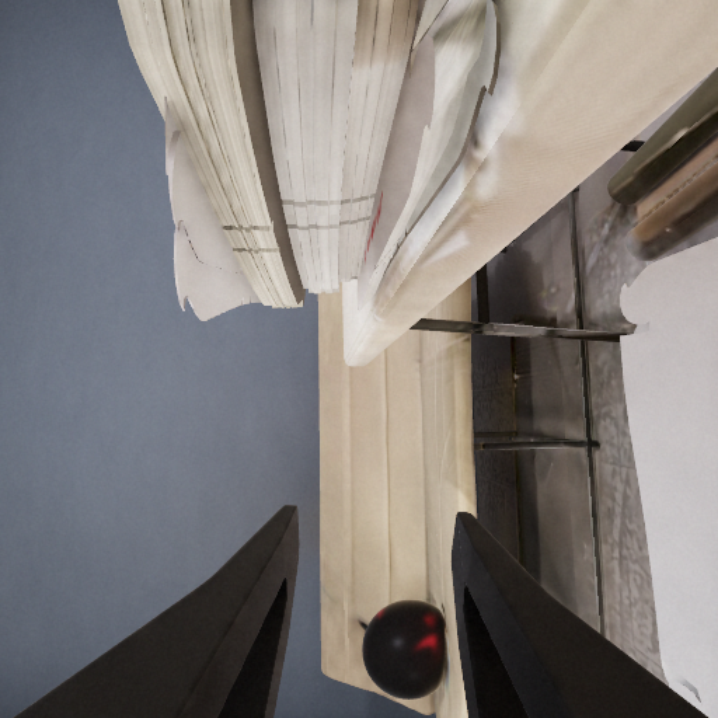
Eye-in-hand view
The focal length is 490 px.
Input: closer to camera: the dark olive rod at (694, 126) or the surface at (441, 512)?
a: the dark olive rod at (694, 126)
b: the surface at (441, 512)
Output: a: the dark olive rod at (694, 126)
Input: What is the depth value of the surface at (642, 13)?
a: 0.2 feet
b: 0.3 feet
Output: b: 0.3 feet
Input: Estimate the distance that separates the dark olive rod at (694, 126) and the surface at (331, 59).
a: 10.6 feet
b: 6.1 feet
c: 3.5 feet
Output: c: 3.5 feet
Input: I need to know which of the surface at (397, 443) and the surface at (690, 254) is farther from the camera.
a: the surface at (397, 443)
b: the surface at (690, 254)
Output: a: the surface at (397, 443)
